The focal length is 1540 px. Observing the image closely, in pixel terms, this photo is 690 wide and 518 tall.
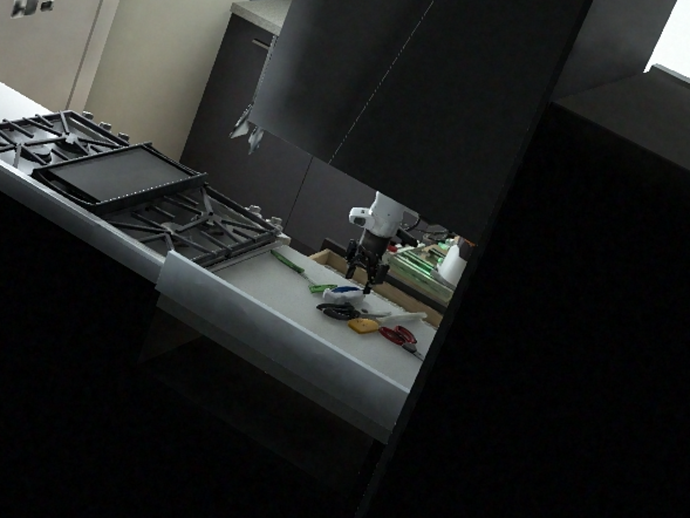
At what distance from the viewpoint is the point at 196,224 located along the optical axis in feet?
13.27

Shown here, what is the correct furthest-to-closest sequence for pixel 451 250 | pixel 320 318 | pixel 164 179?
pixel 451 250 → pixel 164 179 → pixel 320 318

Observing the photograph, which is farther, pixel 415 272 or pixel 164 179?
pixel 415 272

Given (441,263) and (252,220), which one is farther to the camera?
(441,263)

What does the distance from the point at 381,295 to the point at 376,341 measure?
57.9 centimetres

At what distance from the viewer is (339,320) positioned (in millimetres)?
3941

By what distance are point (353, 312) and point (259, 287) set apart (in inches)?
9.97

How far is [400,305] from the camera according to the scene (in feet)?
14.65

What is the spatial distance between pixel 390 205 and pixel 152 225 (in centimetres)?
61.2

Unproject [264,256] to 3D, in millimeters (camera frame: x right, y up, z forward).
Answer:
(-217, 8, 4137)

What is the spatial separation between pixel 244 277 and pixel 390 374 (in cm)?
48.2

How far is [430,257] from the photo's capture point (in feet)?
16.32

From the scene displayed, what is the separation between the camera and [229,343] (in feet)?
11.97

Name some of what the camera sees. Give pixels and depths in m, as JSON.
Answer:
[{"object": "black-handled shears", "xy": [343, 309], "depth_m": 3.973}, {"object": "red-handled scissors", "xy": [410, 347], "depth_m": 3.925}, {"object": "griddle plate", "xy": [149, 174], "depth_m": 4.162}, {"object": "stove grate", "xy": [224, 252], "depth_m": 3.976}]

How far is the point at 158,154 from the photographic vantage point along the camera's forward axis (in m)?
4.30

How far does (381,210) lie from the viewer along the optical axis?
13.008 feet

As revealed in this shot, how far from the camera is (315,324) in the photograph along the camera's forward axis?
12.696ft

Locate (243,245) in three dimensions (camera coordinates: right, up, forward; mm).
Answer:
(-268, 35, 4052)
